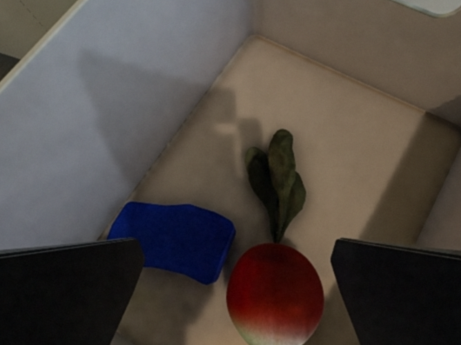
The gap between the jaw tips and the blue sponge at (194,249) is about 15 cm.
The side of the gripper that pixel (315,26) is on is the right.
The remaining forward travel before the fingers are even with pixel (29,80) is 9 cm.
The side offset from the fingertips to pixel (183,295) works out to 6 cm to the left.
The forward offset of pixel (183,295) from the gripper's fingertips along the gripper's axis is 8 cm.
The camera's distance to pixel (315,26) comes out to 28 cm.
